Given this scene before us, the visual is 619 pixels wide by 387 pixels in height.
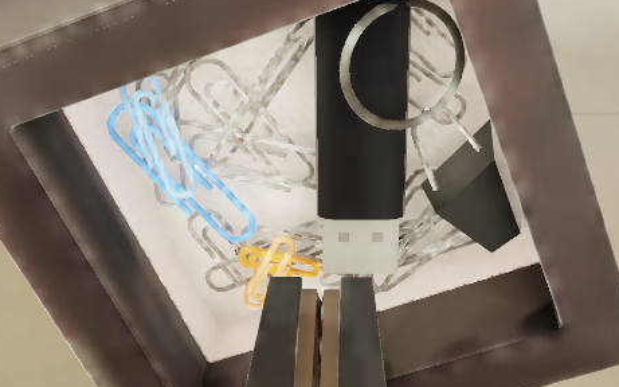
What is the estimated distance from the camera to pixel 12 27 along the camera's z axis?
14.7 centimetres

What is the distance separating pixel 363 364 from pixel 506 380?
0.050 meters

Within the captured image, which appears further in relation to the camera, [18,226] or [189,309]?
[189,309]

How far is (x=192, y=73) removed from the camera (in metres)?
0.172

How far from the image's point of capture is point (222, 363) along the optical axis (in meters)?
0.186

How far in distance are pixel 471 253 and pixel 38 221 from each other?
0.240 ft

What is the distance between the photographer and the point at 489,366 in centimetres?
16.2

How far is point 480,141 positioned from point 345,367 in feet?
0.183

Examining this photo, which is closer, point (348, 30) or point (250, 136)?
point (348, 30)

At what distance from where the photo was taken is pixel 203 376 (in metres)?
0.183

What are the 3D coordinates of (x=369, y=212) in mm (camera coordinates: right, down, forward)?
(9, 3, 164)

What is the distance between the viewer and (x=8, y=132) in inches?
5.73

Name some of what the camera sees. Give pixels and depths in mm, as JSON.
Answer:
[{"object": "small black binder clip", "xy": [469, 178], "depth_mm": 161}, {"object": "black usb stick", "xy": [359, 184], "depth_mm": 162}]

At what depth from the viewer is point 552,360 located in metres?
0.161

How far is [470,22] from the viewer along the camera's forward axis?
135 mm

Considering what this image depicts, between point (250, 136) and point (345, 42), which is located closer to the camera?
point (345, 42)

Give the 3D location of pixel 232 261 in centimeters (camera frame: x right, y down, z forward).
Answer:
(-1.3, 1.2, 18.8)

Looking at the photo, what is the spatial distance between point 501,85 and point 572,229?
0.97 inches
